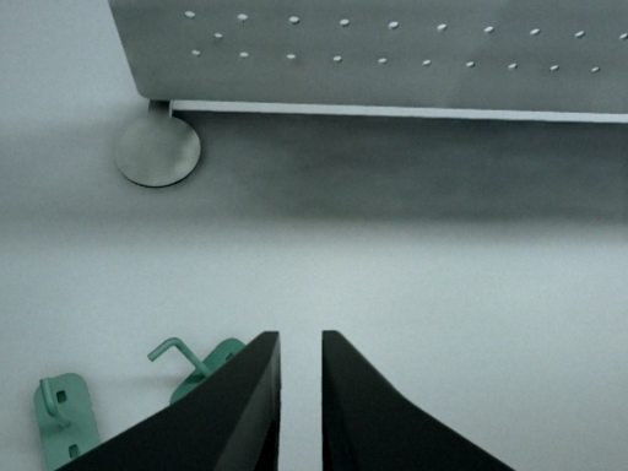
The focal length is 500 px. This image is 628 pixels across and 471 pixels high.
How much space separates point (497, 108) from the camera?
327 millimetres

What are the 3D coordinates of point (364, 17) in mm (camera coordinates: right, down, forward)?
(26, -111, 255)

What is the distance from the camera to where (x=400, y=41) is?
27.0cm

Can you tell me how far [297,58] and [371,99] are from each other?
0.193 feet

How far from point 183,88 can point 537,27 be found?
20.0 centimetres

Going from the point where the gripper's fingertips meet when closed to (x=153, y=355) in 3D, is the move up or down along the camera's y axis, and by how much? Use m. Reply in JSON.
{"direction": "down", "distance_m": 0.029}

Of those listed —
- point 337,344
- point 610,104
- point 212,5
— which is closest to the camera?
point 337,344

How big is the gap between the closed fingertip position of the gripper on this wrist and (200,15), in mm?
216

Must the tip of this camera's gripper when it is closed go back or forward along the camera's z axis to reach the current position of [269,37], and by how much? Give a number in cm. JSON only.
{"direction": "forward", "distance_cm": 17.8}

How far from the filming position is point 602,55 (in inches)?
11.30

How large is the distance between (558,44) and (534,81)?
3.0 centimetres

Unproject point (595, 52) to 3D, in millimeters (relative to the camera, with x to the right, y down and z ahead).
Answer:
(160, -104, 284)

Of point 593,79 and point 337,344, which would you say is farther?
point 593,79

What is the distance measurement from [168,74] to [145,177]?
60 mm

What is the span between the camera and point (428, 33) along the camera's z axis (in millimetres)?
266

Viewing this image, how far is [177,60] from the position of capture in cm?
27.6

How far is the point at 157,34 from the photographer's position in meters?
0.259

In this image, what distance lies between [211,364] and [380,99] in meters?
0.188

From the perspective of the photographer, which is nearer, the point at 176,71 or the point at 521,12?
the point at 521,12

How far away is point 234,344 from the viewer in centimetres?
25.7

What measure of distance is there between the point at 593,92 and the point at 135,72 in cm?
28.0

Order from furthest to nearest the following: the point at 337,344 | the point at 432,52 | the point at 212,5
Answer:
the point at 432,52
the point at 212,5
the point at 337,344

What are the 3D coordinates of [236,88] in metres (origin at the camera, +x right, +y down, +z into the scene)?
(-0.047, -0.088, 0.299)

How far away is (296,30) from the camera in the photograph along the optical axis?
0.853ft

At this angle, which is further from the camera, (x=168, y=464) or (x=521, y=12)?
(x=521, y=12)

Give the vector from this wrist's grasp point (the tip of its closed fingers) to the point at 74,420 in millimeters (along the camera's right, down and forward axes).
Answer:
(-110, 64, 147)

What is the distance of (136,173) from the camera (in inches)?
11.42
